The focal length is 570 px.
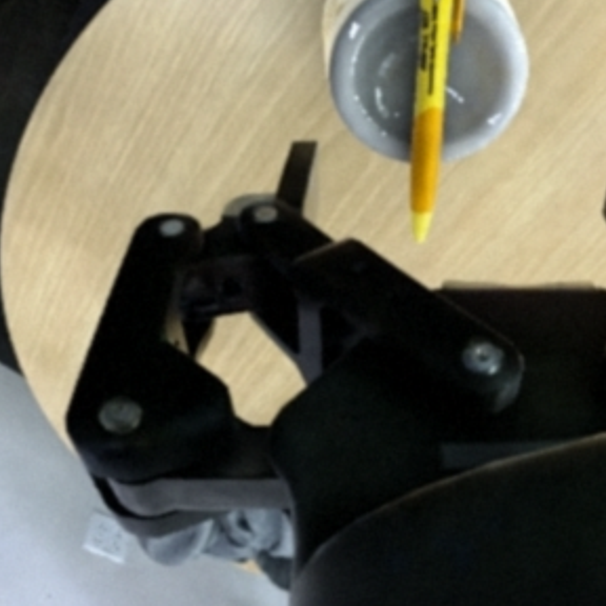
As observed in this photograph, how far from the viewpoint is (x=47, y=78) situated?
1.080 meters

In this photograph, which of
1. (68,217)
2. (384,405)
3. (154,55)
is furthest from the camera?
(68,217)

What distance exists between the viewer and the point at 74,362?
0.469 metres

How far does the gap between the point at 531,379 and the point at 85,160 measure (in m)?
0.322

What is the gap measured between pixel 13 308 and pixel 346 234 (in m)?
0.287

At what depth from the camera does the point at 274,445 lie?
0.077 meters

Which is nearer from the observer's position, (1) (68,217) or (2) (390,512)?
(2) (390,512)

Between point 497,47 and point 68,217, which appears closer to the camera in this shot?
point 497,47

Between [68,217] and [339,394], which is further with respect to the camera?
[68,217]

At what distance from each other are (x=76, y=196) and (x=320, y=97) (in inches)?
6.99

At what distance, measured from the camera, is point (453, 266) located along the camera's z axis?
14.00 inches

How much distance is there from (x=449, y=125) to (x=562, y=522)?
189 mm

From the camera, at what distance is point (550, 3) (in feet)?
0.783

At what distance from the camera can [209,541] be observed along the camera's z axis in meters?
0.561

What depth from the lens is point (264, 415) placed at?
0.480 m

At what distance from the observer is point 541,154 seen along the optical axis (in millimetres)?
297

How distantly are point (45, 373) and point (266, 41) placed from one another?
0.367 m

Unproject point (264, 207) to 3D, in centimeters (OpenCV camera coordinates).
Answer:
(-0.8, -2.0, 11.6)

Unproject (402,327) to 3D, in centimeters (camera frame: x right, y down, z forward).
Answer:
(1.4, 0.4, 8.1)

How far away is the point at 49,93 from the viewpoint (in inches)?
12.07

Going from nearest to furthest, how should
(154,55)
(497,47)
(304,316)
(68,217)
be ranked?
(304,316) → (497,47) → (154,55) → (68,217)

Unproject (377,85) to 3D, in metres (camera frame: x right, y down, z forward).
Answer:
(0.027, -0.079, 0.196)
